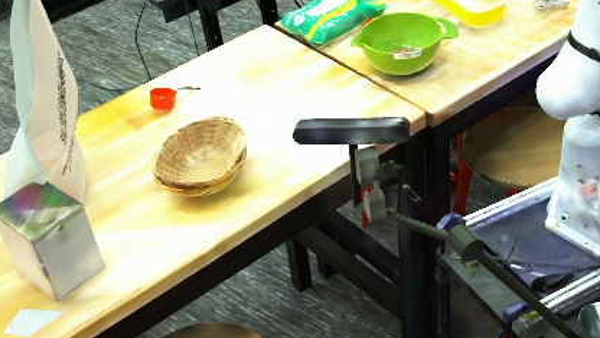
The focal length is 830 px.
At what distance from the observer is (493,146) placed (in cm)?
220.6

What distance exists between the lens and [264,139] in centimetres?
181.9

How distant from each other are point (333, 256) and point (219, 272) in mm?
848

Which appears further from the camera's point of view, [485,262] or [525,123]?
[525,123]

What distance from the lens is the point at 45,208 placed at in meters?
1.460

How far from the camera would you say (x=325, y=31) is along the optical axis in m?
2.084

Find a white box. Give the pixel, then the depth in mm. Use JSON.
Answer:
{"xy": [64, 252], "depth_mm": 1464}

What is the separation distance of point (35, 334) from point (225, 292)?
1.379m

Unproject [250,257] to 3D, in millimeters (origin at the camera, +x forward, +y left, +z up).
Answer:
(1680, 101, -180)

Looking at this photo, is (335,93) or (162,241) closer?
(162,241)

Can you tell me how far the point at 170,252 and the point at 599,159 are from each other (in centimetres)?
84.9

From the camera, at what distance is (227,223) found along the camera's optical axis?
1619 millimetres

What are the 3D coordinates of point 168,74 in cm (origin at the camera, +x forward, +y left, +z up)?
(207.3, 33.0, 23.6)

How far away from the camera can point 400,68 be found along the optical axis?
1892 millimetres

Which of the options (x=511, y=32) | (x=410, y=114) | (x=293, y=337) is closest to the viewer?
(x=410, y=114)

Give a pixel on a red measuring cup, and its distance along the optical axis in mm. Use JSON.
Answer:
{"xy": [157, 100], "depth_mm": 1914}

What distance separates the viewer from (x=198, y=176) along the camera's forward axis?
5.623 feet

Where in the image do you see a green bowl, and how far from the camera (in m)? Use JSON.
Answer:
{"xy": [420, 31], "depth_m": 2.004}

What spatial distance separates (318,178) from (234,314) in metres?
1.147

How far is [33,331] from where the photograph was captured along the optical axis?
4.752 ft
